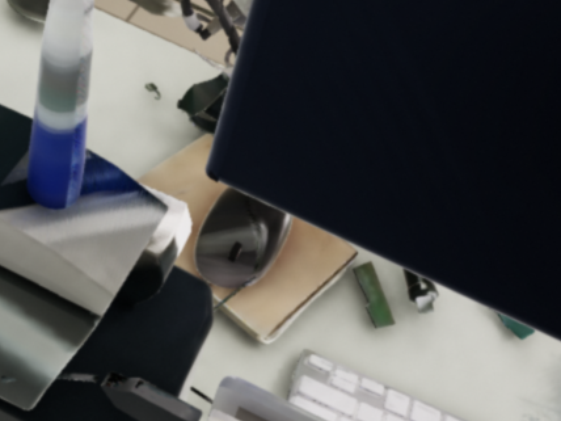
* **distance camera to the blue white pen seen at <67, 80>:** 14.4 inches
* **estimated depth of pixel <386, 300>:** 31.2 inches
* **camera-nearest of the desktop holder seen at <71, 251> and pixel <177, 181>:** the desktop holder seen at <71, 251>
* **pixel <312, 261> distance from lens:** 31.1 inches
* **pixel <328, 383> depth:** 28.8 inches
* **measured distance the desktop holder seen at <71, 251> to the blue white pen seen at <67, 80>:** 3.2 inches
* **range to pixel <129, 182>:** 17.7 inches
* **3D distance between pixel <29, 363> and pixel <312, 261>:** 13.6 inches
